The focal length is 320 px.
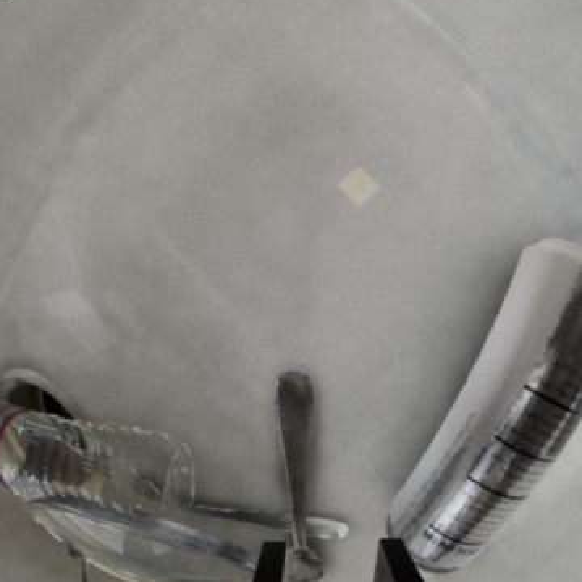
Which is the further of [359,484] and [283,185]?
[359,484]

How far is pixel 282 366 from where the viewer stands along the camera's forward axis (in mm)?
143

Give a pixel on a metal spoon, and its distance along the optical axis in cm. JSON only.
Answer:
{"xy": [307, 565], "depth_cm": 16.1}

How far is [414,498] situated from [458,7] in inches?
8.69

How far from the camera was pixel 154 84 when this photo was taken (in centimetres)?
12.4

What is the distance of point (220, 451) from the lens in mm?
154

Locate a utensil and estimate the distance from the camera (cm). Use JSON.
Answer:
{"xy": [269, 518], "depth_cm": 15.6}

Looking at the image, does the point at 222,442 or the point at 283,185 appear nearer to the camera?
the point at 283,185

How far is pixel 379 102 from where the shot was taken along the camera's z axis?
0.394 feet

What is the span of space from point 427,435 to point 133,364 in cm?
15.8

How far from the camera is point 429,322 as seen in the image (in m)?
0.135

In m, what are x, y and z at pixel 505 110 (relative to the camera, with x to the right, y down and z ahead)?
(0.096, -0.089, 0.111)

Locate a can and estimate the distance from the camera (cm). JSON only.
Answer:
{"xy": [447, 501], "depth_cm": 9.8}

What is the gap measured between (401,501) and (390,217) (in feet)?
0.430

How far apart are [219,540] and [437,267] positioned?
0.163 meters

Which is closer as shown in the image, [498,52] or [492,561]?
[498,52]

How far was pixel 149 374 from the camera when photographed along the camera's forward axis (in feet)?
0.490

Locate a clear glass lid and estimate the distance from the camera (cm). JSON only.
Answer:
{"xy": [149, 545], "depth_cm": 10.1}

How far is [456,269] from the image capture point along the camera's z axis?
130mm

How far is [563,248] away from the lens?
0.087m

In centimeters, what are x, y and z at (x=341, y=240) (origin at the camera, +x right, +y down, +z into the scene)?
(2.1, -2.1, 13.2)

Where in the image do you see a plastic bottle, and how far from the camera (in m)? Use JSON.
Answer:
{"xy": [115, 468], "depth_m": 0.113}
